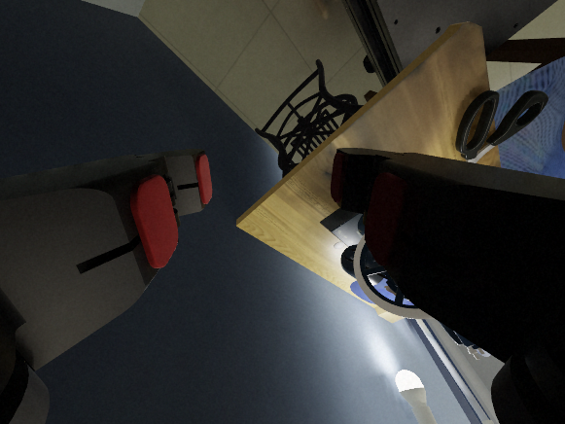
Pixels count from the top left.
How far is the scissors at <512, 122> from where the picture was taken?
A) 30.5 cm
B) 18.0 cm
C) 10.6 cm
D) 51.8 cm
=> A) 30.5 cm
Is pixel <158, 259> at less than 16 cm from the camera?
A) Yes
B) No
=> A) Yes
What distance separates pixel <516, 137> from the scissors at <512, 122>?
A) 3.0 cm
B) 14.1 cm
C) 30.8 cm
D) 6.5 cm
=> C) 30.8 cm
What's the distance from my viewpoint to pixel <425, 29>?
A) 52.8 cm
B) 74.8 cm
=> A) 52.8 cm
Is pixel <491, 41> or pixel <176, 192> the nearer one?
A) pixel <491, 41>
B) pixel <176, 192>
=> B) pixel <176, 192>
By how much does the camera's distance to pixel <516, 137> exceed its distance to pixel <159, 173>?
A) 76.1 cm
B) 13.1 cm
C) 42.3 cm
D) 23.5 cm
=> C) 42.3 cm
